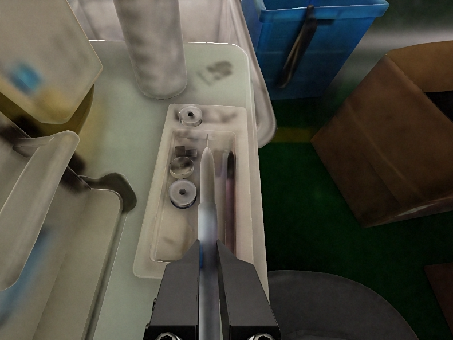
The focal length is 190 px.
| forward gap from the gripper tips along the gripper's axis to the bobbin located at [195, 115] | 119 mm |
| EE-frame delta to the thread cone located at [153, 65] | 53 mm left, 133 mm up, 113 mm forward |
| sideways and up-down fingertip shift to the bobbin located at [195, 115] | 12 mm left, 85 mm up |
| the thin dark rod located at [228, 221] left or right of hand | right |
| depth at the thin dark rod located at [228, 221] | 165 mm |
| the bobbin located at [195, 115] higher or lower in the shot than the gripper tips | higher |
